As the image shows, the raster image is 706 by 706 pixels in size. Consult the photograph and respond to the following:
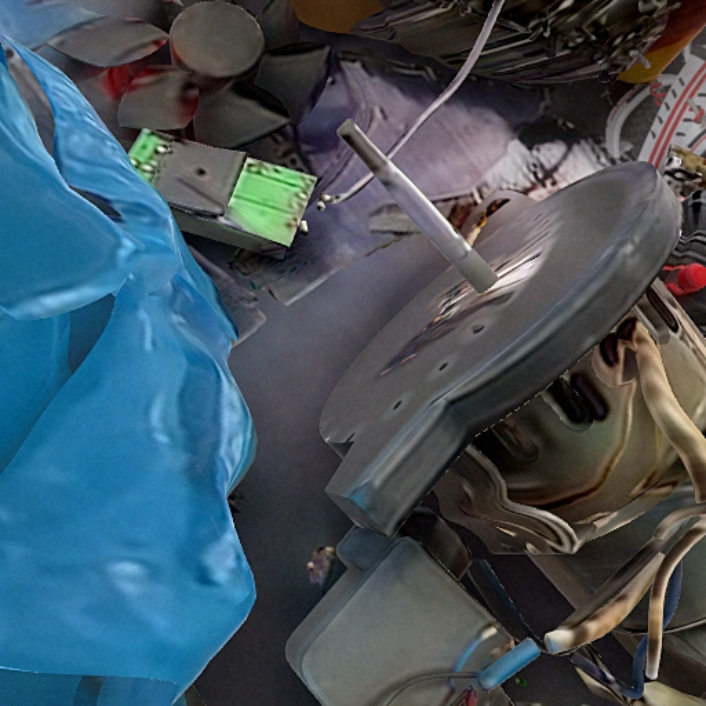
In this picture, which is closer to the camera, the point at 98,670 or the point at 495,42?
the point at 98,670

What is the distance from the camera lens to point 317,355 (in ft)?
0.85

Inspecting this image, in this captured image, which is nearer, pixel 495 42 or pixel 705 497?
pixel 705 497

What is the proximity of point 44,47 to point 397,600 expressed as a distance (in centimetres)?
23.4

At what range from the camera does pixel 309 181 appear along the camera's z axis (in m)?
0.26

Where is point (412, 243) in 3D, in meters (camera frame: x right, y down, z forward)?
(0.023, -0.041, 0.275)

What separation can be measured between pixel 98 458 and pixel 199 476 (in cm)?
2.3

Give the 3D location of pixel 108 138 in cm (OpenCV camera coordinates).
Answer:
(-7.5, -6.6, 22.5)

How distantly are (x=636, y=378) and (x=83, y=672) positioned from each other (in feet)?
0.44

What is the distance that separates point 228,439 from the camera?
0.16 m

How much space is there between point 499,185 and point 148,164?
13.3cm

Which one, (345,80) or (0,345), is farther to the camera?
(345,80)

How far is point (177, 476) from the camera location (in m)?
0.15

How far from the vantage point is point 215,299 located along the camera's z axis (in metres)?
0.20

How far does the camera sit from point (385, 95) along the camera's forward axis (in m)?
0.29

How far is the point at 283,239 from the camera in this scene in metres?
0.24

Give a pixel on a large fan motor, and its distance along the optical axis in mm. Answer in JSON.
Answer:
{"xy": [556, 374], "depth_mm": 152}

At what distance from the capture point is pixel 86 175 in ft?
0.71

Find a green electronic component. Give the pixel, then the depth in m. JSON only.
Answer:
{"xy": [224, 197], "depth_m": 0.239}
